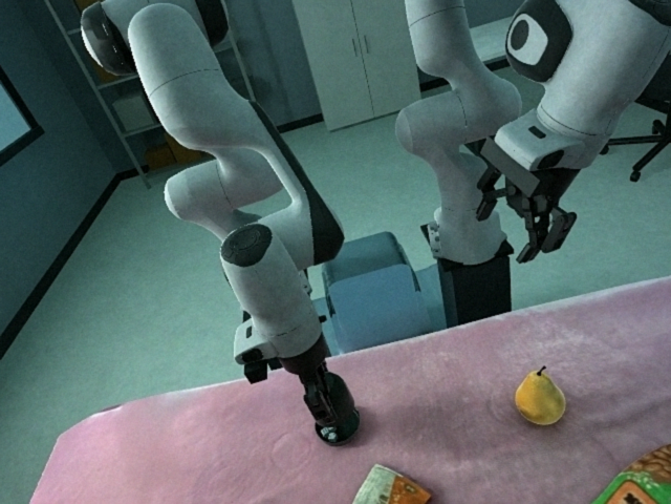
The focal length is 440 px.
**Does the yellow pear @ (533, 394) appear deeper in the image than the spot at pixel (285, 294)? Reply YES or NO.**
YES

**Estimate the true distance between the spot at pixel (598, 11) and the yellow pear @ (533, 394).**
I get 52.3 centimetres.

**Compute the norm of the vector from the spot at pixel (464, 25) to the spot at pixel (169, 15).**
Around 54.7 centimetres.

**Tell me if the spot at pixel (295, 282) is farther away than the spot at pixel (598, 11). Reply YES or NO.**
YES

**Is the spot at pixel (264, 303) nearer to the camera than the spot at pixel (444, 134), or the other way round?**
I'd say the spot at pixel (264, 303).

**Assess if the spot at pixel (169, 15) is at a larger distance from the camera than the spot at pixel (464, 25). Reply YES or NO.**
NO

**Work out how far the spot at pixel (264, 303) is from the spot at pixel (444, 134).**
53.0 centimetres

